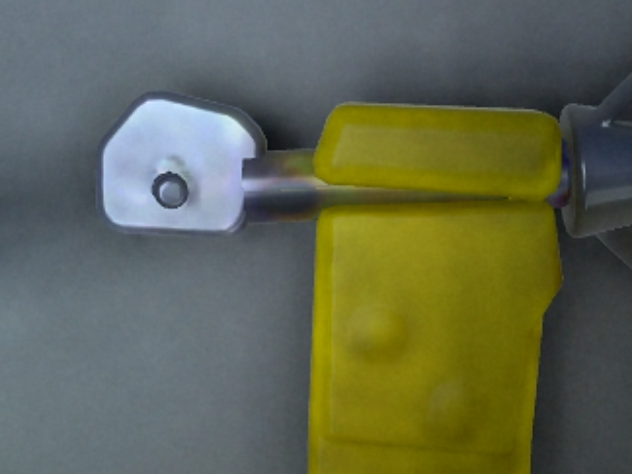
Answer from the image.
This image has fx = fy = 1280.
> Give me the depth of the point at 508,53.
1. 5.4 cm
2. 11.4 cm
2. 11.4 cm
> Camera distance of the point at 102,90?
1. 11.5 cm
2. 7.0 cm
1. 11.5 cm
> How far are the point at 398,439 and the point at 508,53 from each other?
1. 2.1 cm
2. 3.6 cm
2. 3.6 cm
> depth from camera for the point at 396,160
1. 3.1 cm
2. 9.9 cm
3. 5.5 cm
2. 9.9 cm
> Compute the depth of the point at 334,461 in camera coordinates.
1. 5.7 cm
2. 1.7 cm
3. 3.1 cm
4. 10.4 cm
4. 10.4 cm
